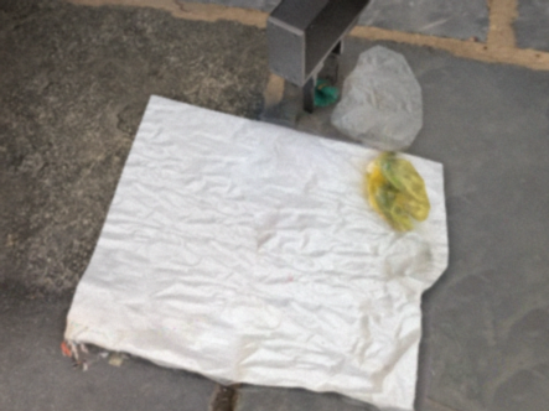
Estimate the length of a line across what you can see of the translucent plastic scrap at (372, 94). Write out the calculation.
Real span ~ 10.8 cm
Edges: (343, 83), (422, 114)
Span in the image = sqrt((422 - 343)**2 + (114 - 83)**2) = 85 px
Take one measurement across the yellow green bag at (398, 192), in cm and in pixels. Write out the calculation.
Real span ~ 6.7 cm
Edges: (369, 200), (424, 186)
Span in the image = sqrt((424 - 369)**2 + (200 - 186)**2) = 57 px
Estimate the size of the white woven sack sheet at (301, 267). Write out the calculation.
Real span ~ 36.2 cm
Edges: (104, 226), (421, 293)
Span in the image = sqrt((421 - 104)**2 + (293 - 226)**2) = 324 px
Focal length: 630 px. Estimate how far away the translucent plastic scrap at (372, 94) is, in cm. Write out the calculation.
Depth = focal length * real span / span in the image = 630 * 10.8 / 85 = 80.0 cm
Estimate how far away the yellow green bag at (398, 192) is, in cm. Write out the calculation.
Depth = focal length * real span / span in the image = 630 * 6.7 / 57 = 74.1 cm
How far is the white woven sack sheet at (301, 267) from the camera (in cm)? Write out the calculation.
Depth = focal length * real span / span in the image = 630 * 36.2 / 324 = 70.4 cm
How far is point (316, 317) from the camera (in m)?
0.678
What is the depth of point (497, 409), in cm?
64.6
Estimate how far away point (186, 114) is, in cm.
79.2
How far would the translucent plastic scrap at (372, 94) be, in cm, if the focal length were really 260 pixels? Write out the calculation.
Depth = focal length * real span / span in the image = 260 * 10.8 / 85 = 33.0 cm
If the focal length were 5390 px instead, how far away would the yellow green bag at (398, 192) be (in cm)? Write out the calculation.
Depth = focal length * real span / span in the image = 5390 * 6.7 / 57 = 633.6 cm
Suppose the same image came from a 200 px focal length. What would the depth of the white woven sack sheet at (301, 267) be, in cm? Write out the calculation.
Depth = focal length * real span / span in the image = 200 * 36.2 / 324 = 22.3 cm
